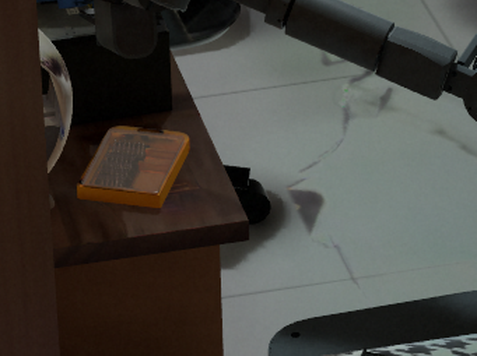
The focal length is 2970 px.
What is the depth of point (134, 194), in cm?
316.0
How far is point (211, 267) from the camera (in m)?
3.165
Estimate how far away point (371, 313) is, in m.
3.791
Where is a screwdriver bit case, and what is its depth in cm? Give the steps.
Position in the image: (140, 173)
Opposite edges: (89, 160), (178, 171)
Apparent span = √((178 − 89)² + (171 − 160)²) = 90 px
Physical span ≈ 9.7 cm
Depth = focal length × physical span / apparent span = 2970 × 9.7 / 90 = 320.1 cm
